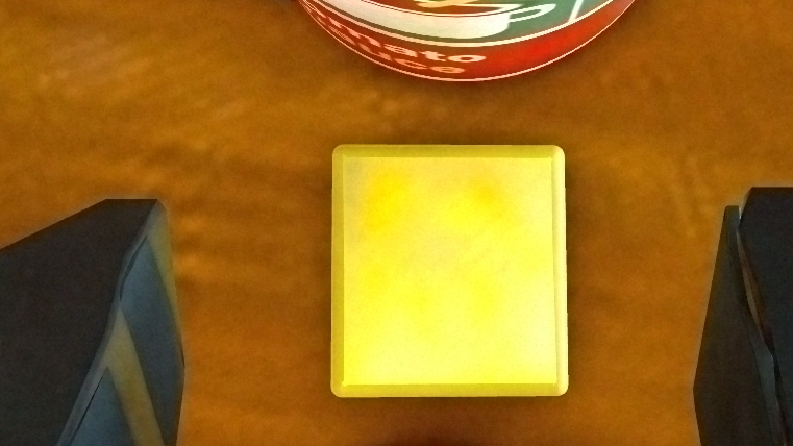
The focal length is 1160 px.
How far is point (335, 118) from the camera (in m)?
0.173
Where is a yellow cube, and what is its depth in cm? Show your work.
Location: (409, 240)
Edges: (449, 144), (449, 396)
Apparent span = 396 - 144 = 252 px
Physical span ≈ 3.1 cm
Distance from the camera = focal length * physical span / apparent span = 1160 * 3.1 / 252 = 14.3 cm
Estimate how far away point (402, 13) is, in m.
0.130
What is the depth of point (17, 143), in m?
0.173
